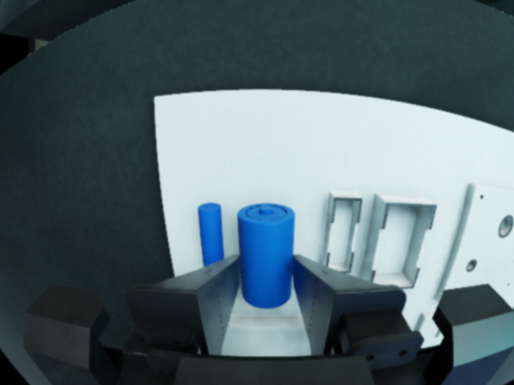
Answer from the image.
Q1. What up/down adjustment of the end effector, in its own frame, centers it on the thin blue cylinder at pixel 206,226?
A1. up 0.018 meters

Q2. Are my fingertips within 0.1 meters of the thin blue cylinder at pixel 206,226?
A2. yes

